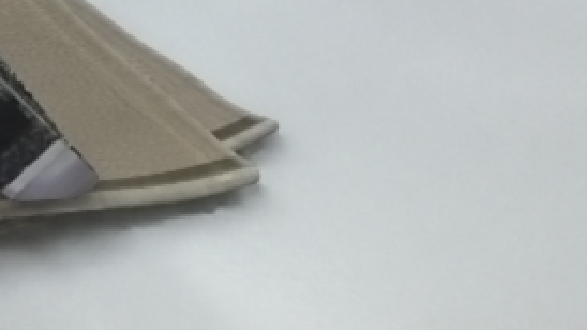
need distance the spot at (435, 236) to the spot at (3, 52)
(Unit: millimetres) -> About 224 millimeters
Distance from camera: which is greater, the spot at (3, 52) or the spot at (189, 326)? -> The spot at (3, 52)
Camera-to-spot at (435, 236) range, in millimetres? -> About 584 millimeters
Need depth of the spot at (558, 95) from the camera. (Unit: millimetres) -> About 692 millimeters
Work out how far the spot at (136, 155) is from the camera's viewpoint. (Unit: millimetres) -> About 608 millimeters
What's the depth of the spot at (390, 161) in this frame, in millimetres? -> About 633 millimeters
